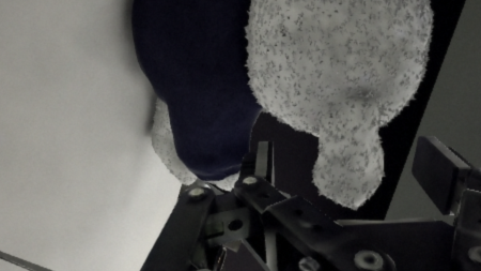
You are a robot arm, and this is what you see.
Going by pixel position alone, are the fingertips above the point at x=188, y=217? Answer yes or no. yes
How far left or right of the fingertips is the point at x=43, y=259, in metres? 0.198 m left
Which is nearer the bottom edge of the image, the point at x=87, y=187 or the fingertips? the point at x=87, y=187
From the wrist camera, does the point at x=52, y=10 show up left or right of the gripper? left
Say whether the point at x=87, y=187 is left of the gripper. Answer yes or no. yes
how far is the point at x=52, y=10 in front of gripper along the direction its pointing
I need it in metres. 0.022 m
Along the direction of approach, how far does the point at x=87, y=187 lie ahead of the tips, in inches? 2.5 in
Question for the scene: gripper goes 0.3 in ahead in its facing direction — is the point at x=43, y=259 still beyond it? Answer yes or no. yes
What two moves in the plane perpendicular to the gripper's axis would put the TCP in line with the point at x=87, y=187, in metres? 0.182 m left and 0.060 m down
